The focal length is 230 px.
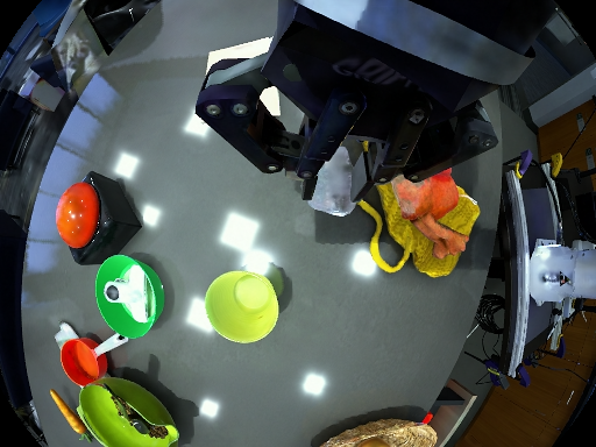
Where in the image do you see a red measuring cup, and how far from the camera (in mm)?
[83,367], 246 mm

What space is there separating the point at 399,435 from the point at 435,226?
0.390 metres

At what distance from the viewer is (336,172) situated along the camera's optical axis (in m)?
0.163

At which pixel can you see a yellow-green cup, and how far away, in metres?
(247,307), 0.300 metres

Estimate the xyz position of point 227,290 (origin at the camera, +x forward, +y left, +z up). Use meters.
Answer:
(0.277, 0.089, -0.084)

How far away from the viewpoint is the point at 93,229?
22.2cm

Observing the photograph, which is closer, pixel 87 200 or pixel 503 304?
pixel 87 200

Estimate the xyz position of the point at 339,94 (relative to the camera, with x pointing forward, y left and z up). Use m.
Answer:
(0.065, -0.013, 0.040)

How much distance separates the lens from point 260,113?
0.101 metres

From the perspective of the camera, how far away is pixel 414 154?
11.8 cm

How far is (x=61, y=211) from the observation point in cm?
19.2

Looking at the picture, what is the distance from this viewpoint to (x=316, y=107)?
0.080 m

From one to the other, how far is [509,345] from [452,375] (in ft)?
3.908

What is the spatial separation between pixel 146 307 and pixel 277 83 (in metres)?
0.351

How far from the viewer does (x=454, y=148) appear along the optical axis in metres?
0.094

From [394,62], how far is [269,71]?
1.68 inches

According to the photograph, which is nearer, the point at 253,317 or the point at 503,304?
the point at 253,317

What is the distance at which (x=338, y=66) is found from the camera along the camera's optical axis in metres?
0.061

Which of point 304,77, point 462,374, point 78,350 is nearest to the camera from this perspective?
point 304,77

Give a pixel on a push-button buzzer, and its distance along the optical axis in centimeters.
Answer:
(103, 208), 23.3 centimeters
